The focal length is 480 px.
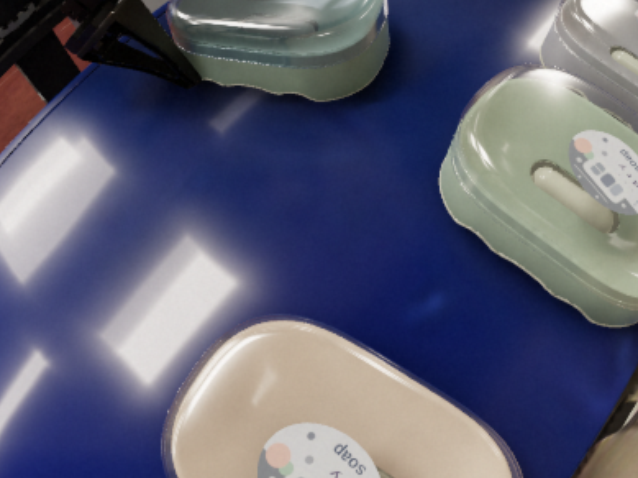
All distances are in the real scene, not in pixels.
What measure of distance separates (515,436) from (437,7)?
0.903 ft

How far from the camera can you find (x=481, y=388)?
194 millimetres

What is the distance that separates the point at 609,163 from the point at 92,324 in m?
0.26

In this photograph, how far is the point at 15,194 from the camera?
0.28 m

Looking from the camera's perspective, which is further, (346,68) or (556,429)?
(346,68)

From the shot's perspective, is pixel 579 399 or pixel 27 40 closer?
pixel 579 399

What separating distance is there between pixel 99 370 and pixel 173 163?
121 mm

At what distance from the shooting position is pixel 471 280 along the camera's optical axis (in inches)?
8.48

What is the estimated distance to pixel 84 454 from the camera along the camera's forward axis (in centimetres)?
20.1

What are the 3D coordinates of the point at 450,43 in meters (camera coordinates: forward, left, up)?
(0.282, -0.081, 0.128)

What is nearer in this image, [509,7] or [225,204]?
[225,204]

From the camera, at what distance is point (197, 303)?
22.7 cm

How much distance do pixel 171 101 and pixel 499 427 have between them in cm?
26.3

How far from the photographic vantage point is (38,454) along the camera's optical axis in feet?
0.67

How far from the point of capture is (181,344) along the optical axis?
8.63 inches

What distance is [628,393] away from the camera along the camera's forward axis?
19.2 cm

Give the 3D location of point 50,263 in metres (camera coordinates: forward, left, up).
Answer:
(0.249, 0.158, -0.011)
